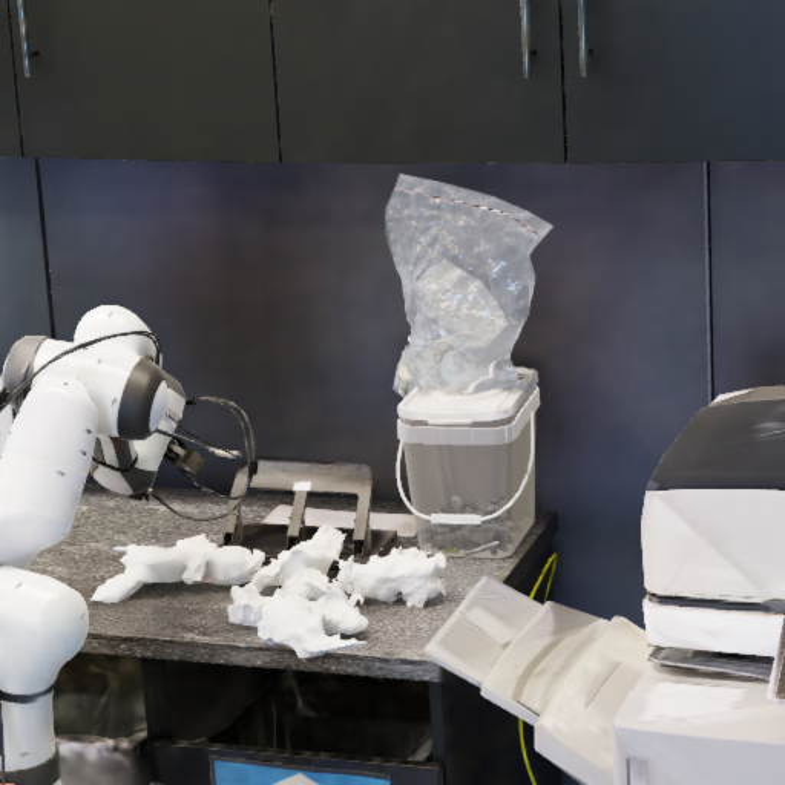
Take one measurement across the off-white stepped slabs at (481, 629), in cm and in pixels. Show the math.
Physical size ≈ 9.5 cm
Endpoints: (456, 610), (506, 648)
Size in pixels = √((506 - 456)² + (648 - 610)²) = 63 px
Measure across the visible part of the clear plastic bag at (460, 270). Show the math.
Physical size ≈ 31.9 cm
Endpoints: (443, 390), (473, 190)
Size in pixels = √((473 - 443)² + (390 - 190)²) = 202 px
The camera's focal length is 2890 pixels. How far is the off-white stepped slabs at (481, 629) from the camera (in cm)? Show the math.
Distance from the camera = focal length · physical size / size in pixels = 2890 · 9.5 / 63 = 435.8 cm
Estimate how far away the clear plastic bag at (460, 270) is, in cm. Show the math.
Distance from the camera = focal length · physical size / size in pixels = 2890 · 31.9 / 202 = 456.4 cm
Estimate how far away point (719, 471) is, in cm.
389.2
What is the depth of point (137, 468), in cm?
407.6
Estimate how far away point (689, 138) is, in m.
4.13
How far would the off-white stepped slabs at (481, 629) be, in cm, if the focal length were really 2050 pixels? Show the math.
Distance from the camera = focal length · physical size / size in pixels = 2050 · 9.5 / 63 = 309.1 cm
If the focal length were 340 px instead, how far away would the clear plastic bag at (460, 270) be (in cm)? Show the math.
Distance from the camera = focal length · physical size / size in pixels = 340 · 31.9 / 202 = 53.7 cm
